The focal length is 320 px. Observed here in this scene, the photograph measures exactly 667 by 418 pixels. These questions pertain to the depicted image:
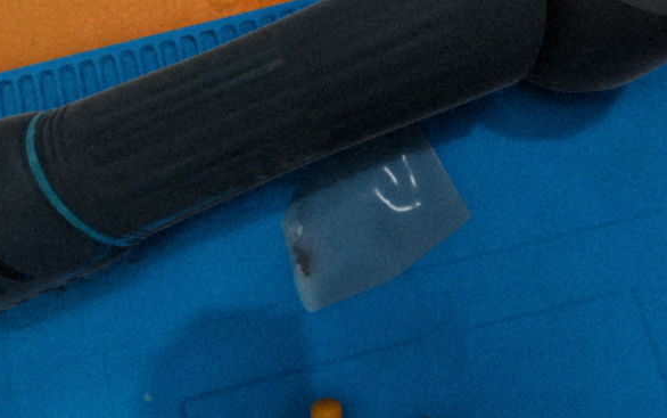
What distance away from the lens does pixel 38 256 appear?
0.064 metres

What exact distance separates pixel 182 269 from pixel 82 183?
0.040 metres

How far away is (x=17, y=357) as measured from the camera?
94mm

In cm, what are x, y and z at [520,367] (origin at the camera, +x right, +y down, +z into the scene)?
(5.2, 4.4, 8.8)

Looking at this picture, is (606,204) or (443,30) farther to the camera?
(606,204)

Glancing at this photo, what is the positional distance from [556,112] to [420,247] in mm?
57

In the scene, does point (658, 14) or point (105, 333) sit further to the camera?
point (105, 333)

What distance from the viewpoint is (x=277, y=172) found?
7.4 cm

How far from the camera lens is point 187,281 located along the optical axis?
0.094 meters

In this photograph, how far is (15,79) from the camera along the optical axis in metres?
0.099

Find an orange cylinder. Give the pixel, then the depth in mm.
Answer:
[320, 408], 83 mm

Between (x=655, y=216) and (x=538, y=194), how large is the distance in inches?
1.30

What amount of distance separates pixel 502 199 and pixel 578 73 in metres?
0.036

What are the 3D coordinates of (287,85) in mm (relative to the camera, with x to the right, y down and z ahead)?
(-9, -24, 62)

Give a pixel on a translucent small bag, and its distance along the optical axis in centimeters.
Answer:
(383,212), 8.9 centimeters

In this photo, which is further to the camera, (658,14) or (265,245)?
(265,245)

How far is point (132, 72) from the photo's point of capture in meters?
0.099

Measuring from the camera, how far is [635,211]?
0.298ft

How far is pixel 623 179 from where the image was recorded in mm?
92
